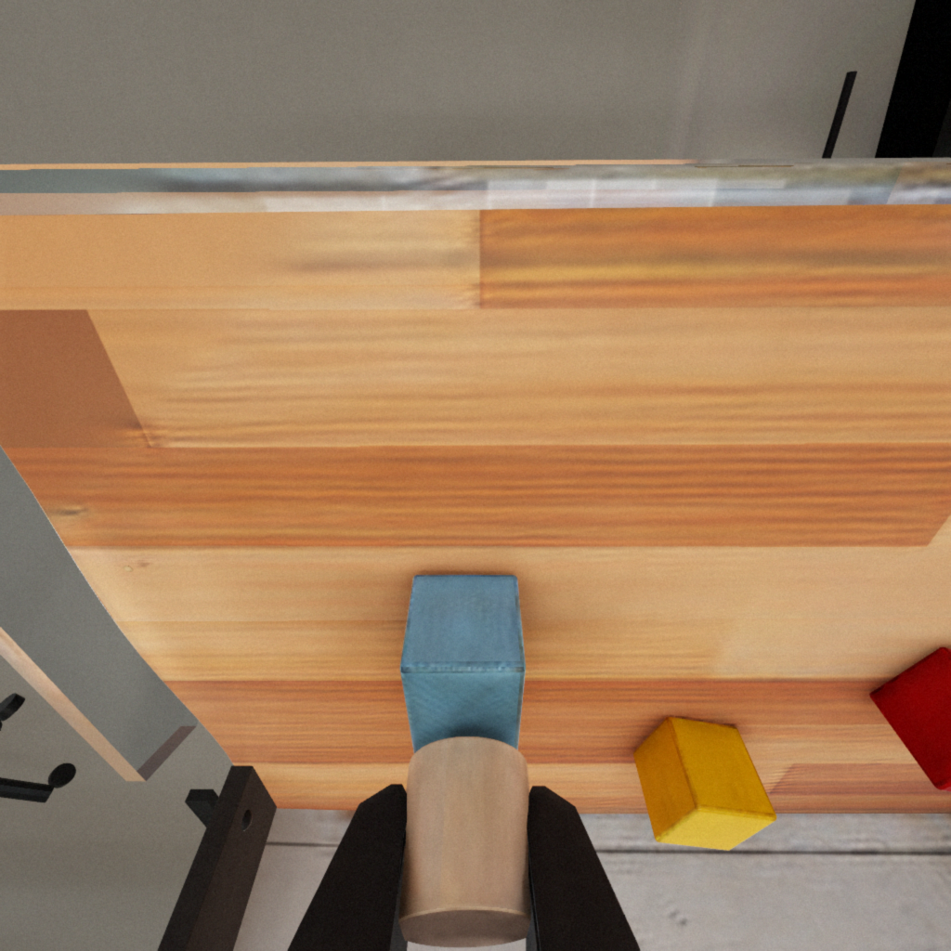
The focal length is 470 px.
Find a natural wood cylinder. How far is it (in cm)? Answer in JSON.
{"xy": [460, 868], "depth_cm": 8.7}
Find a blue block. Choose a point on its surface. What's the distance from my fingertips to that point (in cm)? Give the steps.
Where the fingertips would meet: at (467, 825), depth ≈ 11.0 cm
Blue block: at (485, 673), depth ≈ 10.5 cm
Forward = object depth - fingertip depth = 10.5 - 11.0 = -0.5 cm
Right of the fingertips ≈ 0.4 cm
Down from the fingertips ≈ -3.8 cm
Straight-line distance = sqrt(forward^2 + right^2 + down^2) = sqrt((-0.5)^2 + 0.4^2 + (-3.8)^2) = 3.9 cm
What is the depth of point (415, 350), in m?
0.092
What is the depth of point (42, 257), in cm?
8.3
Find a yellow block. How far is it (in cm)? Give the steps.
Pixel: (727, 791)
Edge pixels: (646, 806), (751, 759)
Apparent span = sqrt((751 - 646)^2 + (806 - 759)^2) = 115 px
Actual span ≈ 4.0 cm
Distance = focal length * actual span / apparent span = 470 * 4.0 / 115 = 16.3 cm
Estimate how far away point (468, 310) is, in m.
0.088
